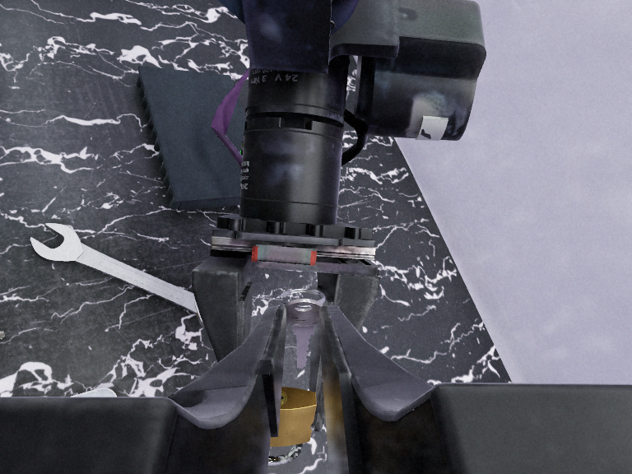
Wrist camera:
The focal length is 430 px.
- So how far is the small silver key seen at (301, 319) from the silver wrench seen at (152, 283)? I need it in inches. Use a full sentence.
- The real-world distance between the small silver key seen at (301, 319) and the silver wrench seen at (152, 283) is approximately 10.5 in.
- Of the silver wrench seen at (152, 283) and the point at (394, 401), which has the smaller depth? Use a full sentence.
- Of the silver wrench seen at (152, 283) and the point at (394, 401), the lower depth value goes to the point at (394, 401).
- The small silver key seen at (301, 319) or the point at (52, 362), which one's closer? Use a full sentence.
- Of the point at (52, 362) and the small silver key seen at (301, 319), the shallower in depth is the small silver key seen at (301, 319).
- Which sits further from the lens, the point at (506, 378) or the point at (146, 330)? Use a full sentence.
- Between the point at (146, 330) and the point at (506, 378), the object deeper in the scene is the point at (506, 378).
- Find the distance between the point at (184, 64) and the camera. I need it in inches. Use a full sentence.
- The point at (184, 64) has a depth from the camera of 19.9 in.
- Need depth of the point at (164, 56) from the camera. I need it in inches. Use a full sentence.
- The distance from the camera to the point at (164, 56) comes out to 19.5 in.
